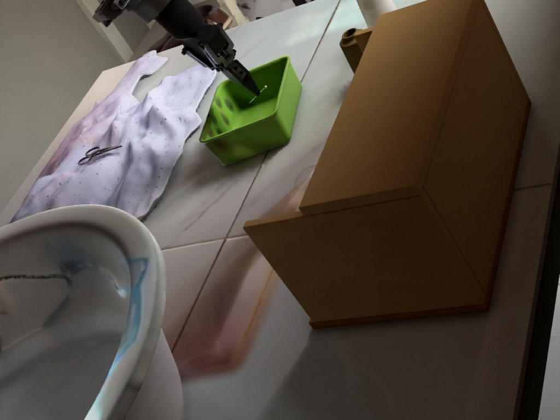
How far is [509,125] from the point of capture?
0.956 meters

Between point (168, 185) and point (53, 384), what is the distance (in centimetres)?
35.3

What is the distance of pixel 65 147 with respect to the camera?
1.530 meters

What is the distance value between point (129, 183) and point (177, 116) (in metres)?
0.144

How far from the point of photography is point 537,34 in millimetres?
1123

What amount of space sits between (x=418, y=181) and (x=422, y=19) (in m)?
0.258

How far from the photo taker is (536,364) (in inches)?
31.58

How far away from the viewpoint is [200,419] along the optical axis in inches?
36.63

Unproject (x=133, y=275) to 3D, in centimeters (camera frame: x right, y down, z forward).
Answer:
(-13.9, 6.2, 87.7)

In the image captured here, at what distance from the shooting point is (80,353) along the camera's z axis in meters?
1.117

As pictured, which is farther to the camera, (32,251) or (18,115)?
(18,115)

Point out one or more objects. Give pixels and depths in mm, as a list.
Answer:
- open brown box (366,246): 823 mm
- green plastic basket (231,141): 1249 mm

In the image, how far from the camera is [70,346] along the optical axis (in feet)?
3.724

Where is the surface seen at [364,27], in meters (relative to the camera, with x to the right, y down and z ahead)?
(0.125, -0.271, 1.376)

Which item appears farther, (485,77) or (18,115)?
(18,115)

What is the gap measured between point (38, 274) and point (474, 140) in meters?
0.540

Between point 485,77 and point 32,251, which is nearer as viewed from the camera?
point 485,77

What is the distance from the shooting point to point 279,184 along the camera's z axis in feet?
3.868
